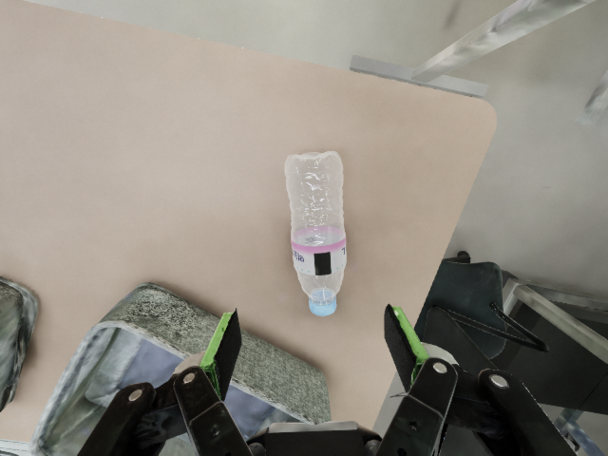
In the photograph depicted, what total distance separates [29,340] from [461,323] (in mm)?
1026

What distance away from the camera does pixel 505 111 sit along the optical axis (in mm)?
1040

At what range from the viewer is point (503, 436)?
0.295 ft

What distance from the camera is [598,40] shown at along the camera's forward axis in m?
0.955

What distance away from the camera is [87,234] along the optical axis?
282 millimetres

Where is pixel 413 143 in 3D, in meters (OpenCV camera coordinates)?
(0.109, -0.084, 0.246)

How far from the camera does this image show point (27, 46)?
8.76 inches

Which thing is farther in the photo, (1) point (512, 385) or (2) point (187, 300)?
(2) point (187, 300)

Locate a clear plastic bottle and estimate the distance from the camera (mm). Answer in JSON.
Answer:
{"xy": [318, 250], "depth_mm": 225}

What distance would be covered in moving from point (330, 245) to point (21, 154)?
0.327m

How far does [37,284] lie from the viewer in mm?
304

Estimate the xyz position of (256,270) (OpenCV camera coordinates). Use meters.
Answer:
(-0.056, 0.050, 0.295)

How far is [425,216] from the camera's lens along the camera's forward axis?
27.1 cm

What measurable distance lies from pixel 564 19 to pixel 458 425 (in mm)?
1517

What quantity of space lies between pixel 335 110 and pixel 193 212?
18.2cm

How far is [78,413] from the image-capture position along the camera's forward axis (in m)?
0.323

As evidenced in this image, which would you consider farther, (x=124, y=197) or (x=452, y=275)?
(x=452, y=275)

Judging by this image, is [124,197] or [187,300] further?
[187,300]
